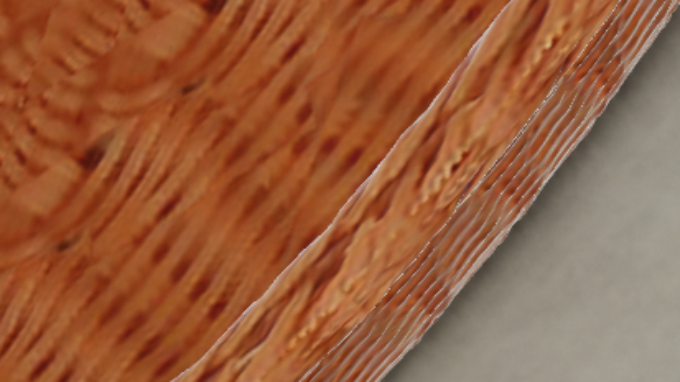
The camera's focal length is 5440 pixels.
Estimate, in the real 3D scene, the distance from the spot at pixel [234, 196] to the spot at pixel [338, 208].

About 2.0 cm

how far away is the spot at pixel [139, 349] from the camera in this shot

About 90.9 cm

Where along the depth axis is the spot at pixel [234, 196], counting from the camera?

About 91.4 cm

What distance is there between the spot at pixel [453, 157] and the spot at pixel [48, 107]?

About 13.2 cm

How far would I have to move to get from the spot at pixel [394, 274] to the spot at pixel [125, 22] in a straight line?

About 13.1 cm

Estimate the distance from the camera to the spot at pixel [453, 157].

About 82.5 cm

How far is the spot at pixel [394, 274] from me, looking through this camera?

About 82.4 cm

